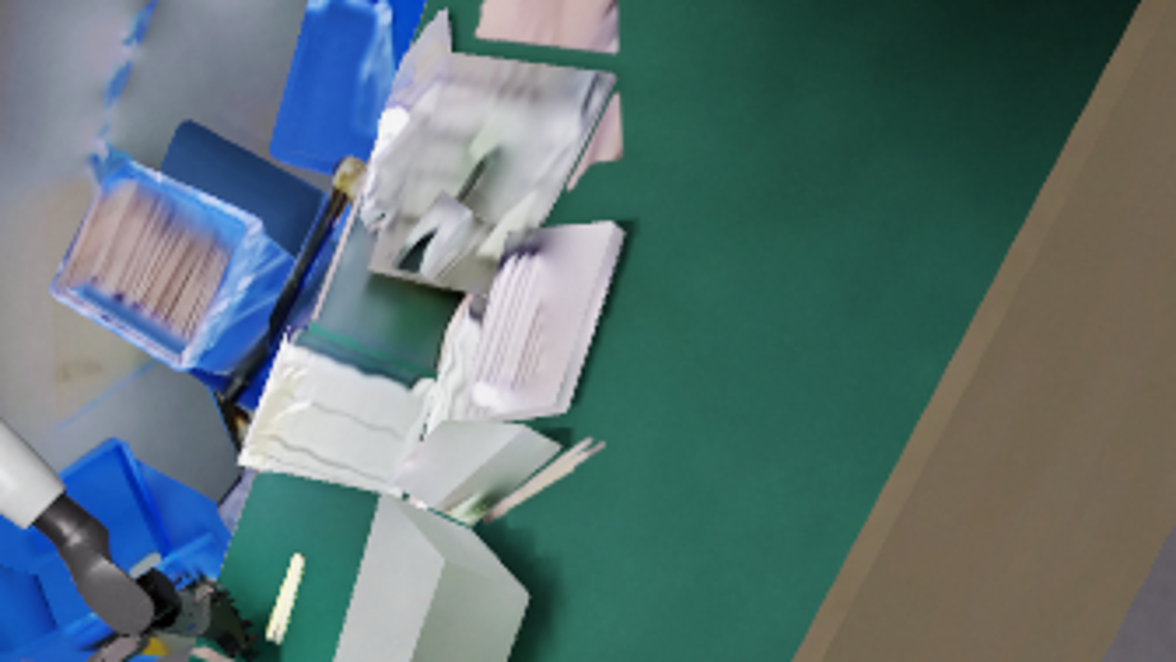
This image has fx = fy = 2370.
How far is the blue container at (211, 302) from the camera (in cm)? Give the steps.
Physical span ≈ 35.1 cm
Edges: (80, 225), (269, 320)
Apparent span = √((269 - 80)² + (320 - 225)²) = 212 px
Distance = focal length × physical span / apparent span = 2370 × 35.1 / 212 = 392.4 cm
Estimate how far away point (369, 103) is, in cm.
411.9
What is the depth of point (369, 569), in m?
2.96
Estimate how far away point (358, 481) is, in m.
3.28
